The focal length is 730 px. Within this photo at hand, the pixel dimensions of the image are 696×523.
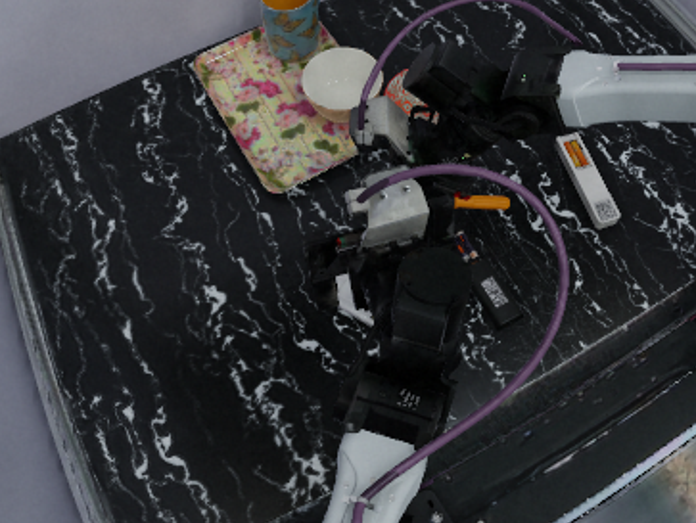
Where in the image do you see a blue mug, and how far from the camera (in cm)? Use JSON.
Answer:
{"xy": [292, 12], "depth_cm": 99.4}

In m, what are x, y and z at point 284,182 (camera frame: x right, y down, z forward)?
(-0.088, -0.108, 1.004)

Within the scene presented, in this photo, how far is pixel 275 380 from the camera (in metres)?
0.89

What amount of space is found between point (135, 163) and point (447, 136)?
1.650ft

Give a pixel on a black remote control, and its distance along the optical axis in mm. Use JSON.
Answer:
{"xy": [493, 297], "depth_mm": 904}

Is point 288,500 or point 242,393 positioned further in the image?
point 242,393

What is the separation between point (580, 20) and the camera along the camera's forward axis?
1118 millimetres

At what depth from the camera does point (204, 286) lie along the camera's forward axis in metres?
0.95

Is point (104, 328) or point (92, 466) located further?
point (104, 328)

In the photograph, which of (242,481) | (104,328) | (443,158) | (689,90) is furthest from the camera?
(104,328)

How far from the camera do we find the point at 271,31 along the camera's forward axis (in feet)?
3.41

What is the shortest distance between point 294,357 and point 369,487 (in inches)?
16.86

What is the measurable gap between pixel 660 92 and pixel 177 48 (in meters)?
0.80

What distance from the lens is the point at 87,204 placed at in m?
1.01

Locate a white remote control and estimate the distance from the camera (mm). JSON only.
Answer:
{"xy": [595, 194], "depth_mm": 952}

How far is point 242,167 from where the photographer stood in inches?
40.30

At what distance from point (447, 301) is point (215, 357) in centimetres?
46.1

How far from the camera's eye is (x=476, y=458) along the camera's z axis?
0.83 metres

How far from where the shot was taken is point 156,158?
1038 mm

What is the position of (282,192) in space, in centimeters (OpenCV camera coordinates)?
(-8.9, -9.3, 98.3)
